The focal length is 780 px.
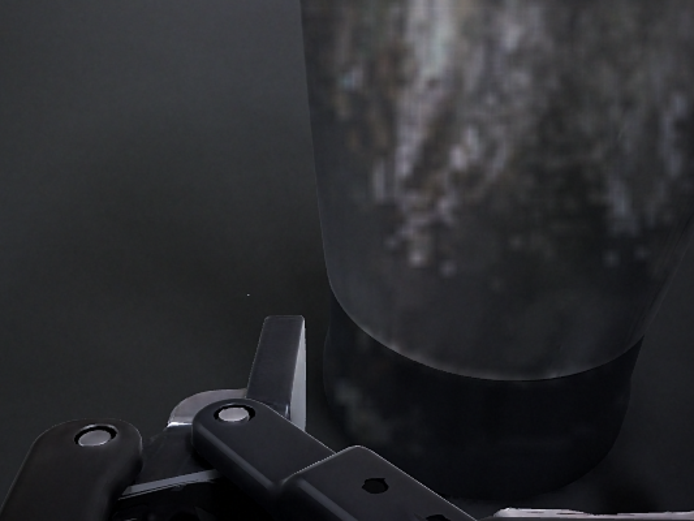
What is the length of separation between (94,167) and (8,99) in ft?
0.256

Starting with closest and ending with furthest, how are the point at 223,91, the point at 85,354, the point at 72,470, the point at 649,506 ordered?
the point at 72,470 → the point at 649,506 → the point at 85,354 → the point at 223,91

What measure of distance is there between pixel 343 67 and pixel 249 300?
0.388 feet

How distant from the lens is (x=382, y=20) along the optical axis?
119 millimetres

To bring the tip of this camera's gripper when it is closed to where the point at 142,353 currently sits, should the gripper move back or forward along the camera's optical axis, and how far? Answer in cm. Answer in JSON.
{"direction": "forward", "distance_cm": 4.7}

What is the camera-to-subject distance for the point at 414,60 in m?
0.119

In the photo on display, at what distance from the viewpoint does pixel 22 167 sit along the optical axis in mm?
298

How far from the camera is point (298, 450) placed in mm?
104

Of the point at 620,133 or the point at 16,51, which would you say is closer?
the point at 620,133

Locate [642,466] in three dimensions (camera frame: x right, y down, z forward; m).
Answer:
(0.072, 0.050, 0.188)

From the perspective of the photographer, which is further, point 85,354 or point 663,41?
point 85,354

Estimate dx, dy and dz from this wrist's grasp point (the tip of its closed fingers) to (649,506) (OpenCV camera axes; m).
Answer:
(0.036, 0.040, 0.008)

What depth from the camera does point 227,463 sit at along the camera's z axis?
4.08 inches

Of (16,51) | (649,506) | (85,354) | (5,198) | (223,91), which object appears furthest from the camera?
(16,51)

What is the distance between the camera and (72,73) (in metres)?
0.369

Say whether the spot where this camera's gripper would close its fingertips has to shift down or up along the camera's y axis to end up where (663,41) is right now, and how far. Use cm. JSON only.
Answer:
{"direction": "up", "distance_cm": 4.8}

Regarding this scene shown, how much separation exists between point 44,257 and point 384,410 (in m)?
0.135

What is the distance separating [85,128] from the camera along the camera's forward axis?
12.80 inches

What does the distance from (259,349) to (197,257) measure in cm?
12.1

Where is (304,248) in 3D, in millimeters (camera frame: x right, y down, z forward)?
(-14, -4, 259)

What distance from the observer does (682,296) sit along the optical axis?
242 millimetres

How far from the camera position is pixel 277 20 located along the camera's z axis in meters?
0.433

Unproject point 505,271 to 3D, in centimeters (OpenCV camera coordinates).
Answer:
(2.8, 0.2, 13.8)

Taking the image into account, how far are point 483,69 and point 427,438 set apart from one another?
89mm

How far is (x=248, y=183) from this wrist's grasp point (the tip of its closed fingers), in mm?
148

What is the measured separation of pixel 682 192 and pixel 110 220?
0.642 ft
